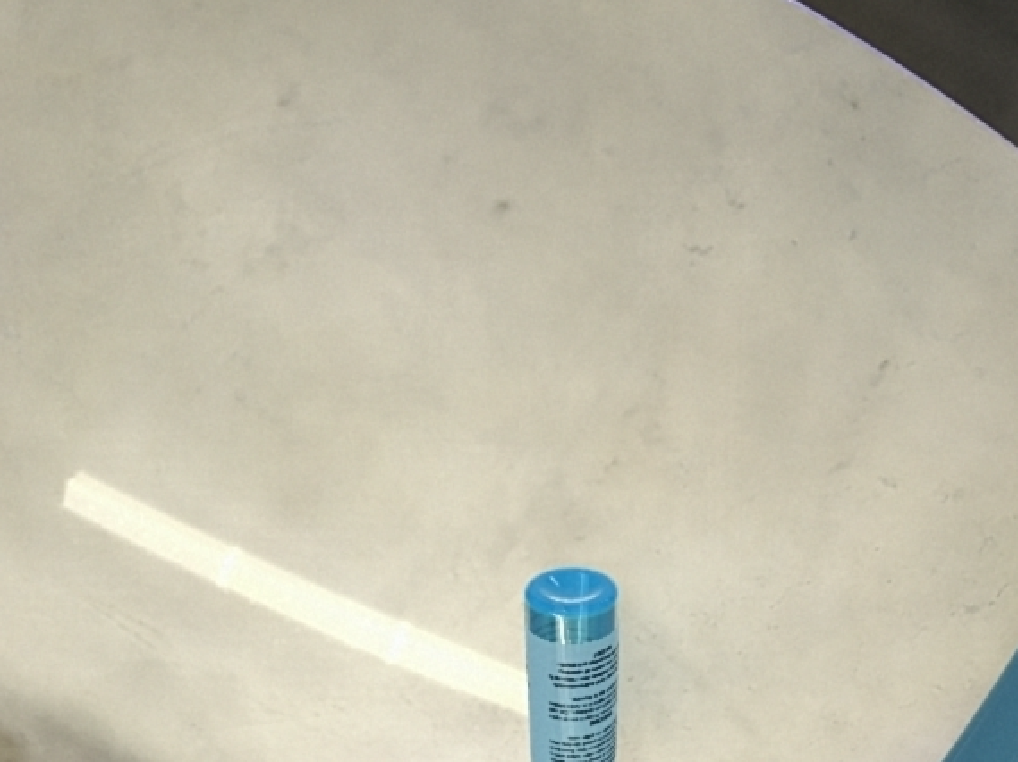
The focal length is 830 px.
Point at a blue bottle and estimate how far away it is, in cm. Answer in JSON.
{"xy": [566, 601], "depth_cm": 25.4}
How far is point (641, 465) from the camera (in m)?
0.27
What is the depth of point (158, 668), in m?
0.30
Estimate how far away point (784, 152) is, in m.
0.23
